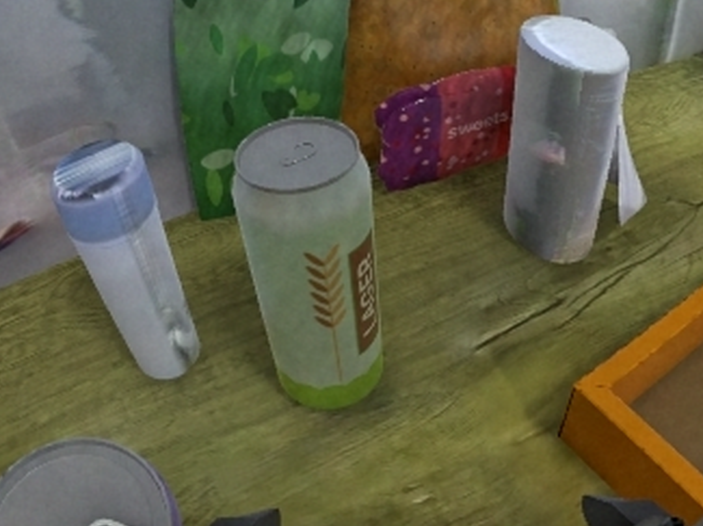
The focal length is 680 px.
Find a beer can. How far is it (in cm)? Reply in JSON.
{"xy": [280, 202], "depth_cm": 27.8}
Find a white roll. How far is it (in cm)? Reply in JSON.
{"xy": [556, 70], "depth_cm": 36.8}
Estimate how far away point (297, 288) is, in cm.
31.1
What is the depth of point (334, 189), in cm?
28.2
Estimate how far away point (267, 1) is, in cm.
40.4
